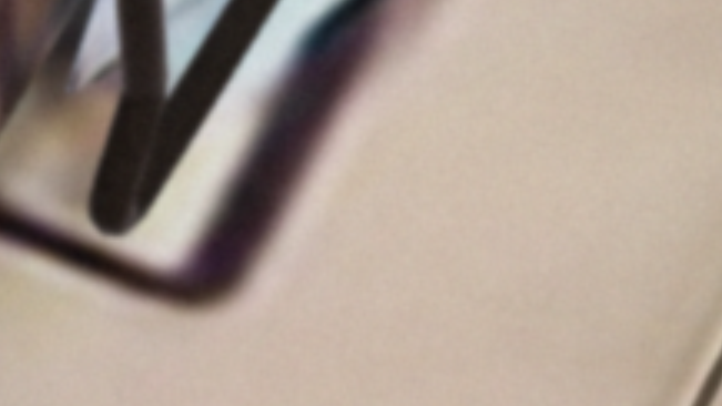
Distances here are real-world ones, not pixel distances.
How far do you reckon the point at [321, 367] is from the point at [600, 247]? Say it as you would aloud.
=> Five centimetres
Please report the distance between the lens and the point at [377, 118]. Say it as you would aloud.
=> Sixty-seven centimetres
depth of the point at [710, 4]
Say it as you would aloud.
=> Sixty-eight centimetres
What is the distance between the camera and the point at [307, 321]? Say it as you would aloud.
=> Sixty-six centimetres
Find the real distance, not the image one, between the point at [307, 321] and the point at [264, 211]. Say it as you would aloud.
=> Two centimetres
